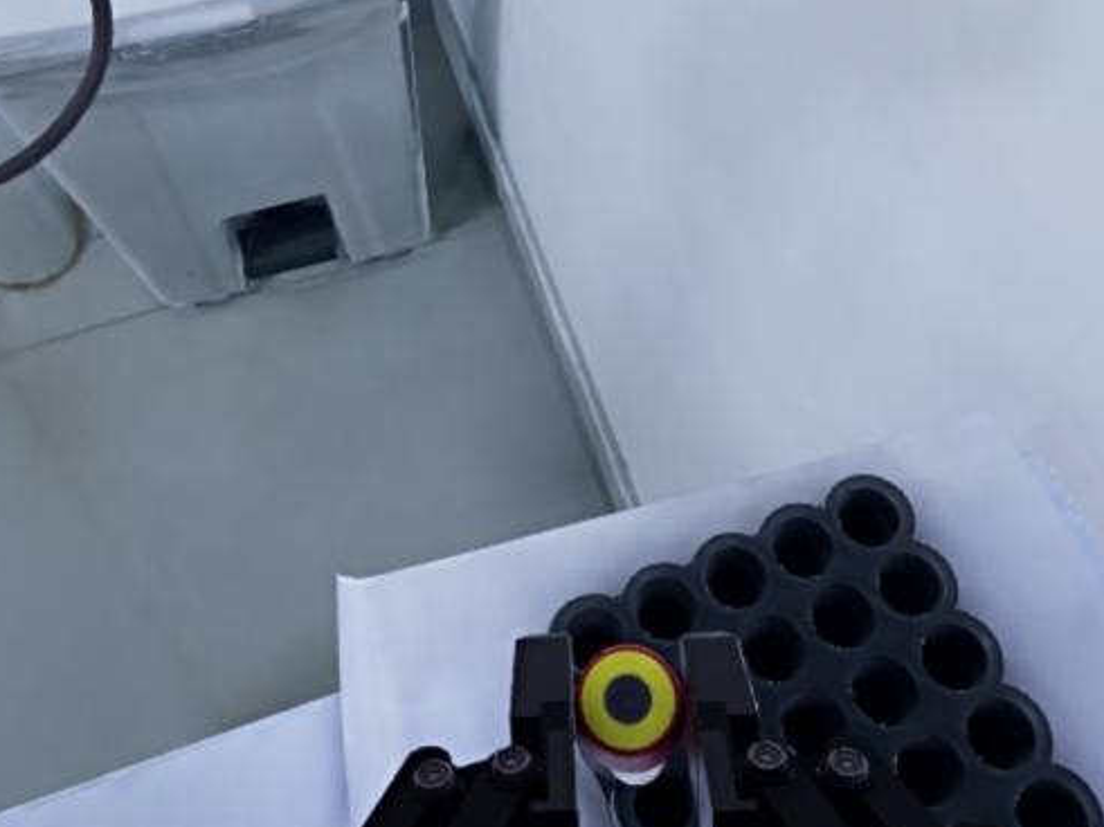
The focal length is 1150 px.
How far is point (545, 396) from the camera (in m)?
1.191
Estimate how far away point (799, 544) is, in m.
0.289
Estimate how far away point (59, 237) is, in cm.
125.3
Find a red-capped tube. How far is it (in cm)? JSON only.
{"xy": [623, 686], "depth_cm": 16.2}
